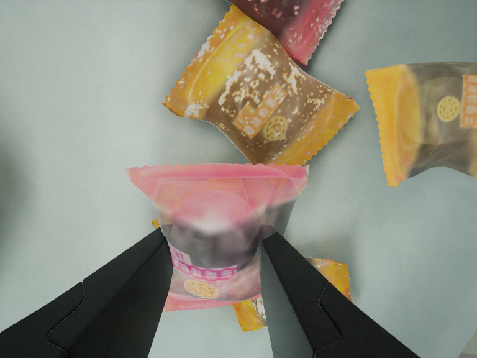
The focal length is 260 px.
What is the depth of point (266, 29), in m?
0.106
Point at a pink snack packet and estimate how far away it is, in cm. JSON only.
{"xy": [227, 227], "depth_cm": 7.3}
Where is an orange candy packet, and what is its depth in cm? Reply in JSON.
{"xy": [240, 92], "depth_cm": 10.1}
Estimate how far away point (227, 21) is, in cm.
10.5
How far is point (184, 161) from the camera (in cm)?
14.1
